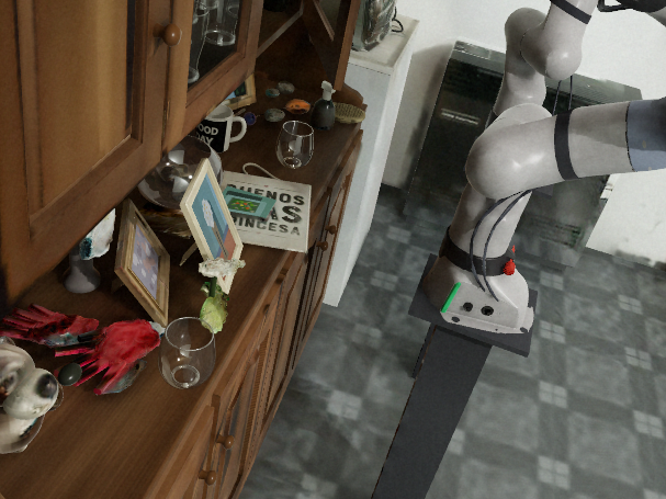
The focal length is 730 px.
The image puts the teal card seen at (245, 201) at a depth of 149.1cm.
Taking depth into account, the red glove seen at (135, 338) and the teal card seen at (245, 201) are 45.4cm apart.
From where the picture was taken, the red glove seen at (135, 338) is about 111.9cm away.
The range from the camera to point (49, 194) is 69.7cm.
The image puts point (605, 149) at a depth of 108.4cm.
